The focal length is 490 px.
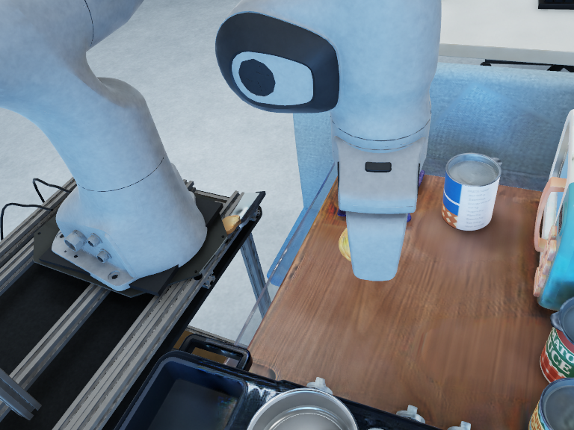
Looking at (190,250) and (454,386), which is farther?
(190,250)

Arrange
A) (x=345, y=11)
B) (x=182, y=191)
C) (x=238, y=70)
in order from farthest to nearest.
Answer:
1. (x=182, y=191)
2. (x=238, y=70)
3. (x=345, y=11)

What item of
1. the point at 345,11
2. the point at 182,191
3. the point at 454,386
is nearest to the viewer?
the point at 345,11

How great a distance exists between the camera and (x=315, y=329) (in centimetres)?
57.4

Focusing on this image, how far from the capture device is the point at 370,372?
526 millimetres

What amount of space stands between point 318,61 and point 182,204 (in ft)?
1.132

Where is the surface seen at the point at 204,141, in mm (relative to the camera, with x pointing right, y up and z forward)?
(-351, 314, 2116)

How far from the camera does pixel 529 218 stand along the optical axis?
2.120ft

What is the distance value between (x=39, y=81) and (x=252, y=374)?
1.103ft

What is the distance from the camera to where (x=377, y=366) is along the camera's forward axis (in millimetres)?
529

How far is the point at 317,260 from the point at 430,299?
154mm

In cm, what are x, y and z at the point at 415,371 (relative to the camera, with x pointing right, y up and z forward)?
(13.7, -16.7, 51.8)

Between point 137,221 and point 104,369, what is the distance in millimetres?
178

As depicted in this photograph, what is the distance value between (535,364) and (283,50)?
1.337 ft

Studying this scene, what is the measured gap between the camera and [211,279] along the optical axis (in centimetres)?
70.3

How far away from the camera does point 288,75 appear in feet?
1.224

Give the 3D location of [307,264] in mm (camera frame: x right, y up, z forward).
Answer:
(27, -65, 646)

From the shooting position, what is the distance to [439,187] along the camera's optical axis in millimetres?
715

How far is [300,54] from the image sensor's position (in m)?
0.359

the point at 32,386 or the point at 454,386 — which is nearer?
the point at 454,386

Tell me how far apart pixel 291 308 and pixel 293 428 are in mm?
175

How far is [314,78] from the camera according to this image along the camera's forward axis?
1.203 feet
